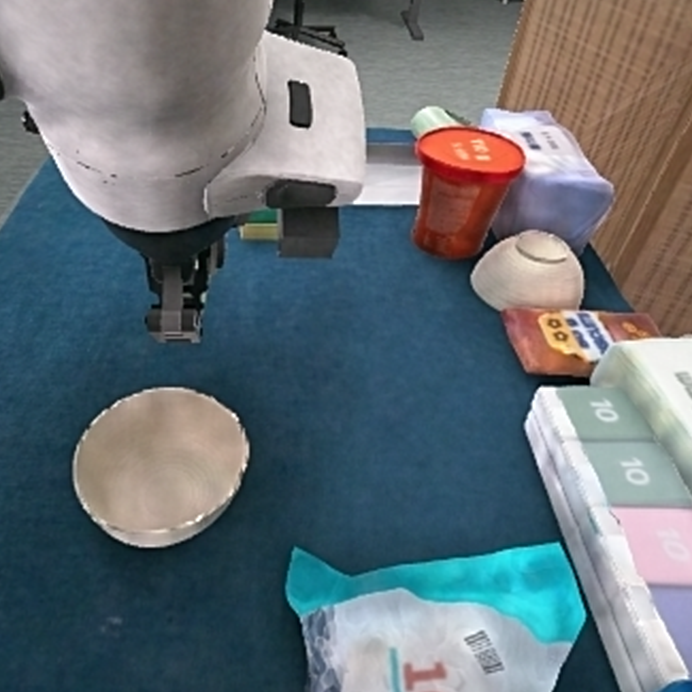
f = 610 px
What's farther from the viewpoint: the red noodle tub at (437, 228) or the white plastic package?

The red noodle tub is more distant.

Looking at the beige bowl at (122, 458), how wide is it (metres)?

Close to 0.115 m.

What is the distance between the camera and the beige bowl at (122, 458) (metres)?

Looks like 0.450 m.

